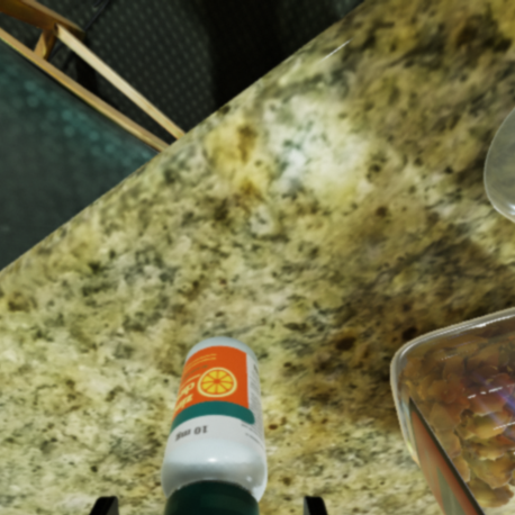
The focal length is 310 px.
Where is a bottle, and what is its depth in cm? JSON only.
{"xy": [214, 444], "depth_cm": 13.3}
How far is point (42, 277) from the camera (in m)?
0.18
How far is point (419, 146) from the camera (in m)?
0.15
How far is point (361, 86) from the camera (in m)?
0.14
